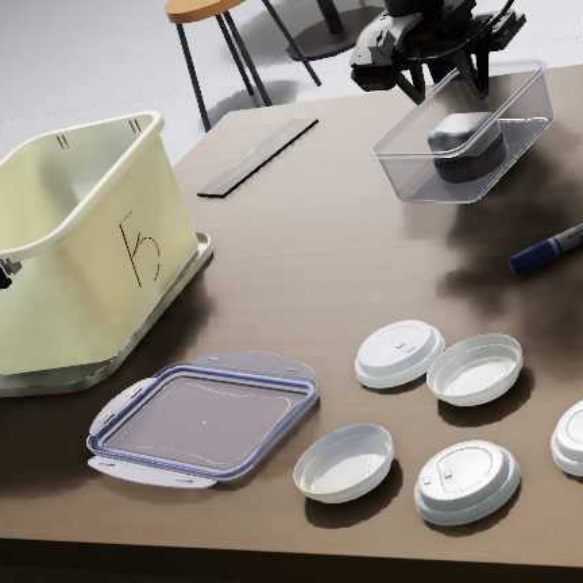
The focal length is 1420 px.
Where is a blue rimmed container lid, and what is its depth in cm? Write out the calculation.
Pixel: (246, 417)
Edge pixels: (94, 453), (317, 388)
Span in pixels = √((317 − 94)² + (453 − 388)²) = 232 px
Physical span ≈ 20.8 cm
Distance = focal length × physical span ÷ span in pixels = 1420 × 20.8 ÷ 232 = 127.3 cm
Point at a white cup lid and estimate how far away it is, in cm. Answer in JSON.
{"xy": [582, 429], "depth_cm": 103.9}
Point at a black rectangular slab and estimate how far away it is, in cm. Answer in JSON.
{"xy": [221, 188], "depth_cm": 167.9}
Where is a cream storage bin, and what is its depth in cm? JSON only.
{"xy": [95, 195], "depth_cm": 136.8}
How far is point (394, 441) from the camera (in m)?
1.135
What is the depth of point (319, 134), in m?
1.736
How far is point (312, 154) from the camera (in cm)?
168.9
